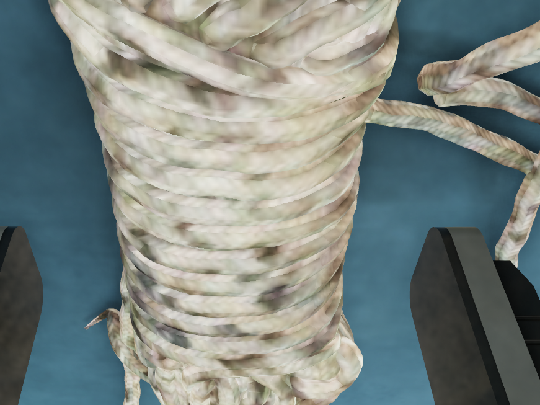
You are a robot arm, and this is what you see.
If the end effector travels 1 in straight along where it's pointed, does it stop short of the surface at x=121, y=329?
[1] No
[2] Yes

1

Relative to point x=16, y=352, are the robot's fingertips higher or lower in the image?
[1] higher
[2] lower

1

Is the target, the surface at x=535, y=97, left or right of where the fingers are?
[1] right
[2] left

1

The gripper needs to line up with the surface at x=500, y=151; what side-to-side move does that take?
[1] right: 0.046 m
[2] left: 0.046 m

1

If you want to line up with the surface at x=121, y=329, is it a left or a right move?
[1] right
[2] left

2

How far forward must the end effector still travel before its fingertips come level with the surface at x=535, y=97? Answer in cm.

1.3 cm

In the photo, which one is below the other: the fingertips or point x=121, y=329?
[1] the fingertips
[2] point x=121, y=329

2

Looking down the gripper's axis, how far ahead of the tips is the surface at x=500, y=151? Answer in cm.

0.9 cm

